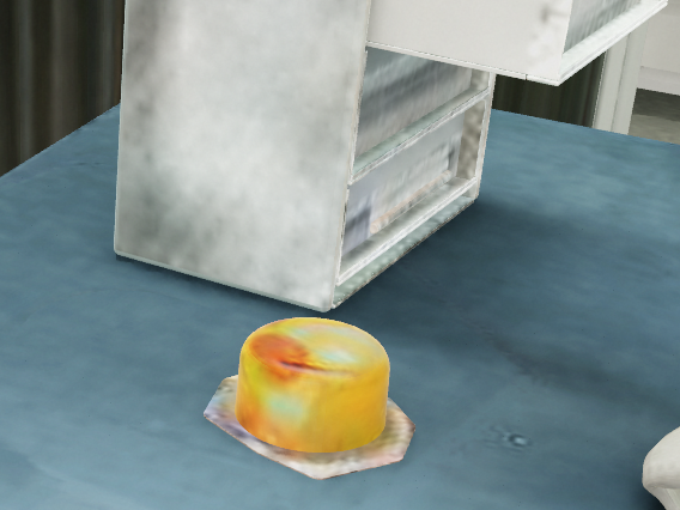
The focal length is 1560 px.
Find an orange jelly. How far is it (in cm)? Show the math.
Position in the image: (344, 410)
Endpoints: (240, 352), (407, 447)
Apparent span = √((407 - 240)² + (447 - 352)²) = 192 px
Physical span ≈ 8.4 cm
Depth = focal length · physical span / apparent span = 1560 · 8.4 / 192 = 68.2 cm
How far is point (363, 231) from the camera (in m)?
0.835
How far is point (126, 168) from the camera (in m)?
0.805
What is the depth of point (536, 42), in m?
0.693
